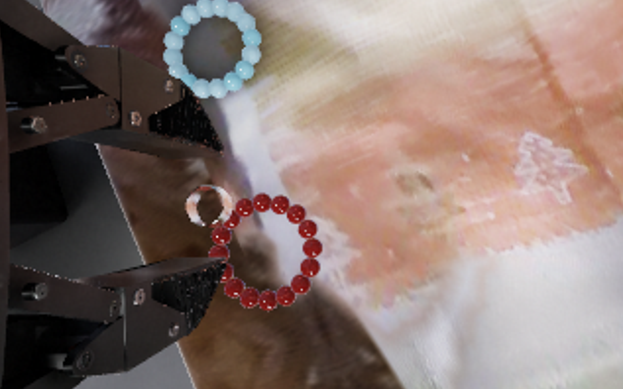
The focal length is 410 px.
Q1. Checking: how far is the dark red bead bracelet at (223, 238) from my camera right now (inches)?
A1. About 10.7 in.

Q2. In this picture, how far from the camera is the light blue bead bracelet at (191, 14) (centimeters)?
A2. About 28.6 cm.

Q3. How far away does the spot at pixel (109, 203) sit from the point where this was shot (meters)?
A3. About 0.665 m.

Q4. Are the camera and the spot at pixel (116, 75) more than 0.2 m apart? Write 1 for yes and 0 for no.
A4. 0

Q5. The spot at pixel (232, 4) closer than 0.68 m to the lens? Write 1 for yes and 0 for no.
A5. 1

